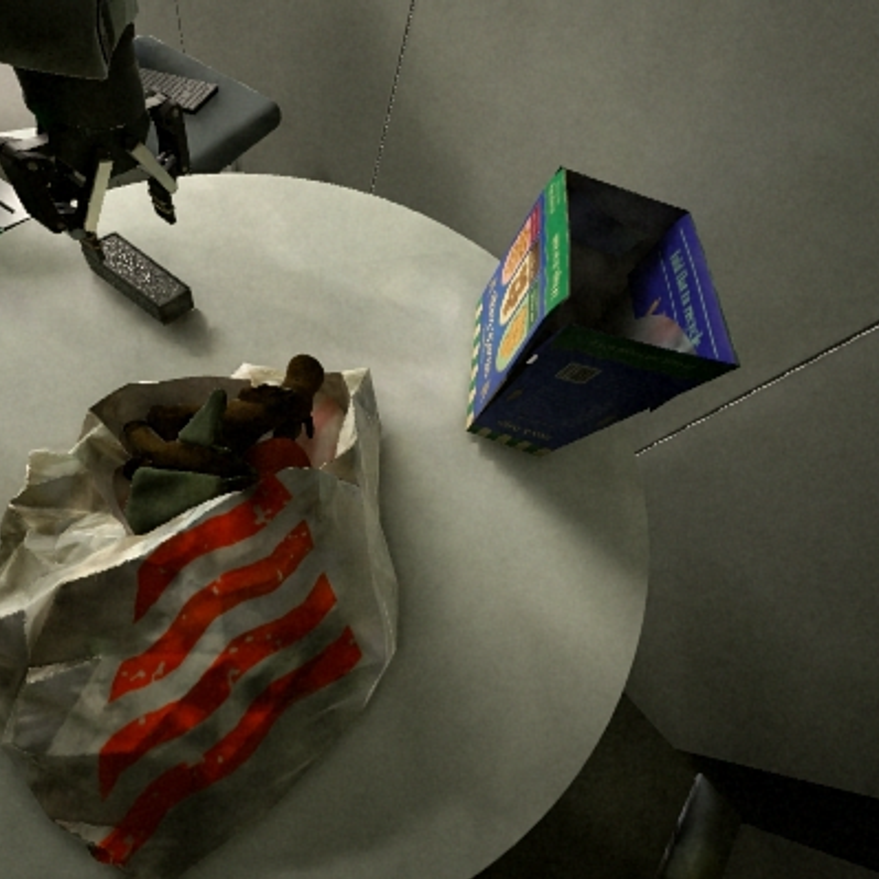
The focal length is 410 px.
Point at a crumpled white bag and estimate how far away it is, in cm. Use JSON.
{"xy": [113, 648], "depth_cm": 30.3}
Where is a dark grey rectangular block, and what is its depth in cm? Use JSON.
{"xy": [137, 269], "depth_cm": 49.5}
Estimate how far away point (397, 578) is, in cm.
44.1
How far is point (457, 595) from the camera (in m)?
0.449
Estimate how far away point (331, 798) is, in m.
0.348
